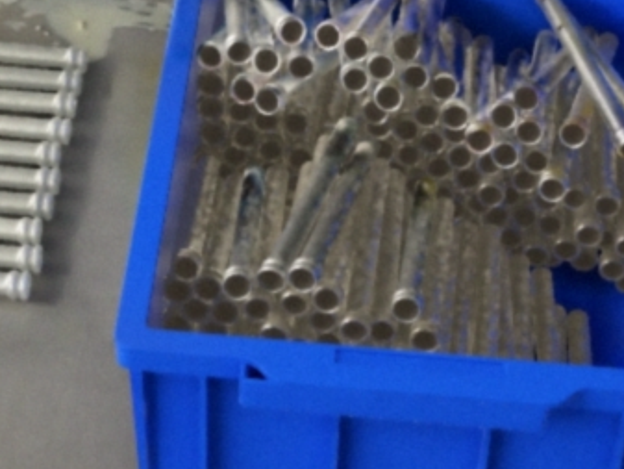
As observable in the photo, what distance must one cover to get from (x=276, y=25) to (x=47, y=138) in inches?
7.33

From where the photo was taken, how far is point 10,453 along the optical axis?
1296 millimetres

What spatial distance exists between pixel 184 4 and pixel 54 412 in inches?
8.51

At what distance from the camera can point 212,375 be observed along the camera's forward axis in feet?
3.858

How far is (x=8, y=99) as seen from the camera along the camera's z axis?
58.23 inches

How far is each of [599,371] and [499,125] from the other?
21.6 centimetres

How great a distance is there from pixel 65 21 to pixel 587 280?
1.172 ft

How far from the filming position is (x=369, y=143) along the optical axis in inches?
51.94

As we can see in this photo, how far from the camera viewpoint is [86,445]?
1302 mm

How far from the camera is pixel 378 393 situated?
1.158 metres

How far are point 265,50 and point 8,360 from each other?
0.205 m

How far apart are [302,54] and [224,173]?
9.2cm

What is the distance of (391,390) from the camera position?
1.156 m

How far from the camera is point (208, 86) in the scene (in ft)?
4.452

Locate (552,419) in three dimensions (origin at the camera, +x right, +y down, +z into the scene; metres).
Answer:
(0.107, 0.082, 1.195)

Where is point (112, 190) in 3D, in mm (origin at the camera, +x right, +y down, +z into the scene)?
(-108, -24, 1444)

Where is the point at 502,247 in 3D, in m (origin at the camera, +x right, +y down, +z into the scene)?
(0.097, 0.007, 1.358)

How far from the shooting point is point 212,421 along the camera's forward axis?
1213 millimetres
